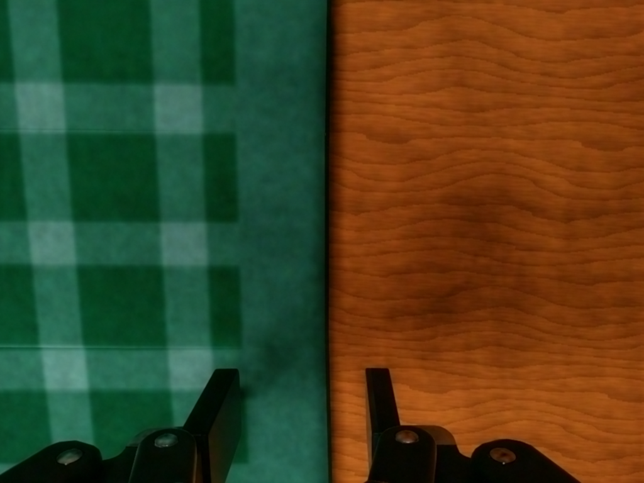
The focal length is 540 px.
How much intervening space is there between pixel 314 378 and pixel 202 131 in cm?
8.4

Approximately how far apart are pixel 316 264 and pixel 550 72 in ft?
0.293

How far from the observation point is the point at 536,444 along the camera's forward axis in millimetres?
178

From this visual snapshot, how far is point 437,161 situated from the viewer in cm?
16.2

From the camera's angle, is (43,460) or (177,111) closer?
(43,460)

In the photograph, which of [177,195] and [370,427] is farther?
[177,195]

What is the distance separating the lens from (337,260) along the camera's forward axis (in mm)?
169

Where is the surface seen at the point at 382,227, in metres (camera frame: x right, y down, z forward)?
(0.019, -0.004, 0.167)

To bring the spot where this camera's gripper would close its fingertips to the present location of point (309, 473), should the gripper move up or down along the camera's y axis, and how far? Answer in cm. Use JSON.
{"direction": "down", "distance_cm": 2.9}

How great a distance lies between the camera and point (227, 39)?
0.153 m

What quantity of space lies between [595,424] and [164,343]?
143mm

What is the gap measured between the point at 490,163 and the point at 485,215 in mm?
16

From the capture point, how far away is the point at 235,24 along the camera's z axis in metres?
0.153

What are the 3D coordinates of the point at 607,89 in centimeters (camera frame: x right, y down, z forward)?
(8.4, -4.5, 15.7)

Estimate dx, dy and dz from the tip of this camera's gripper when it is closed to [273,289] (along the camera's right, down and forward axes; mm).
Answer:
(-9, -32, 6)

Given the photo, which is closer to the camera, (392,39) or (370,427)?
(370,427)

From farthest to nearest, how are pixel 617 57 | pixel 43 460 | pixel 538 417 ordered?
pixel 538 417, pixel 617 57, pixel 43 460

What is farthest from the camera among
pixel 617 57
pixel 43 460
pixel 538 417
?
pixel 538 417

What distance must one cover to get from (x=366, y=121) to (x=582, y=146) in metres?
0.065

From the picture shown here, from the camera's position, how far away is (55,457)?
10.9cm

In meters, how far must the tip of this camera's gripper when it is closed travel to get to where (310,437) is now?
0.022

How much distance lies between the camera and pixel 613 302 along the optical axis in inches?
6.64

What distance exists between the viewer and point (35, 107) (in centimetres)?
15.8

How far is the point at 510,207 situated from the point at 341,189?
52 millimetres

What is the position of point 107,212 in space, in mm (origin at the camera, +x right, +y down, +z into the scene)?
(-65, -9, 163)

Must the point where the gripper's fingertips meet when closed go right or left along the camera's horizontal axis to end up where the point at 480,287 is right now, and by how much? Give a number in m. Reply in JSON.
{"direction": "right", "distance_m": 0.056}

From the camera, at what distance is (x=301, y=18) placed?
0.498 ft
